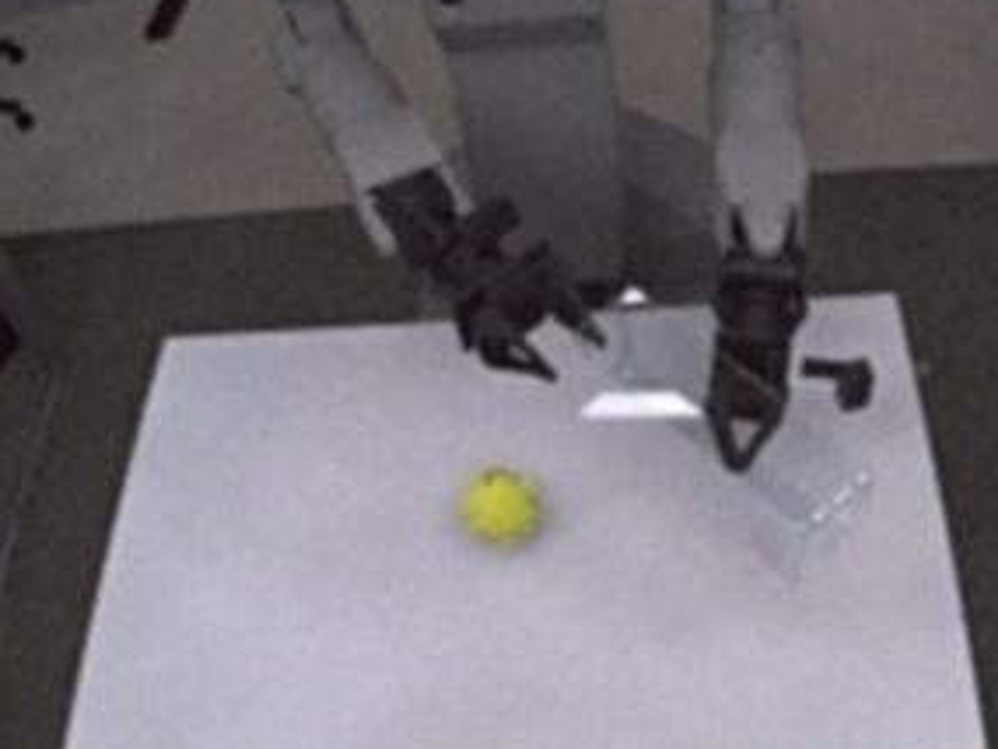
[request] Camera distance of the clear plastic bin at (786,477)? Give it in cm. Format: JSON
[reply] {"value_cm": 74.6}
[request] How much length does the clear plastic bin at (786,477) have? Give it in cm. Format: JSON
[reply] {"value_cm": 26.1}
